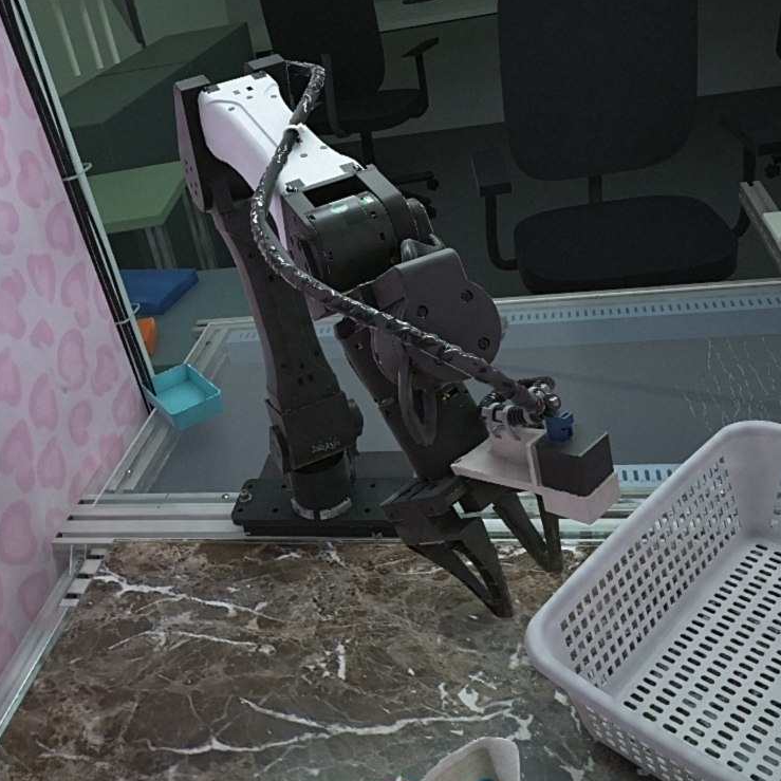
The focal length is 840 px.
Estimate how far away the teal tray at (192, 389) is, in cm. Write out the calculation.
Real span ≈ 8.6 cm
Edge pixels: (155, 408), (211, 382)
Apparent span = sqrt((211 - 155)^2 + (408 - 382)^2) = 62 px
Distance from the camera = focal length * real span / apparent span = 840 * 8.6 / 62 = 116.5 cm
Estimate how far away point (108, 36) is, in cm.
102.5
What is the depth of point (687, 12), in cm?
199.5
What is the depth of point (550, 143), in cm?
215.0
